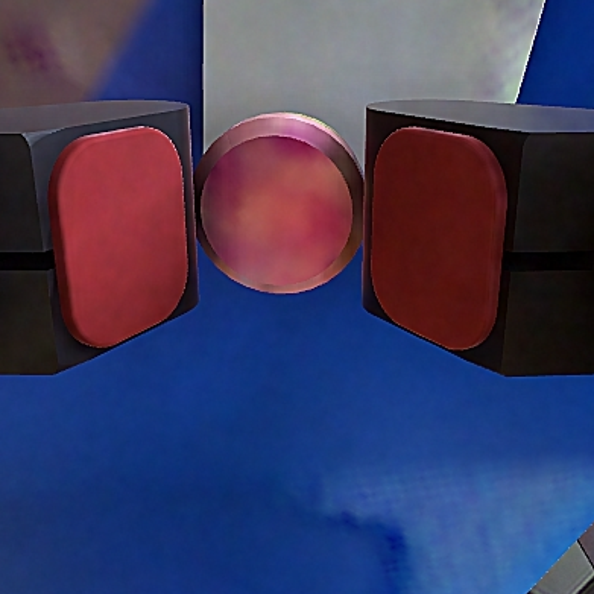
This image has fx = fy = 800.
**Question:** how far away is the pink jar at pixel (x=310, y=190) from point (x=257, y=204)
**Answer:** Approx. 1.1 cm.

**Question:** Which sits further from the lens, point (x=547, y=190) or the pink jar at pixel (x=310, y=190)?
**Answer:** The pink jar at pixel (x=310, y=190).

**Question:** Camera distance of point (x=216, y=47)?
**Answer:** Approx. 20.8 cm.

**Question:** Distance, point (x=401, y=17) to point (x=547, y=190)?
**Answer:** Approx. 10.5 cm.

**Question:** Judging from the image, how far is point (x=363, y=61) from point (x=392, y=225)?
**Answer:** Approx. 8.6 cm.

**Question:** Compute the depth of point (x=392, y=225) in camera coordinates.
**Answer:** Approx. 13.8 cm.

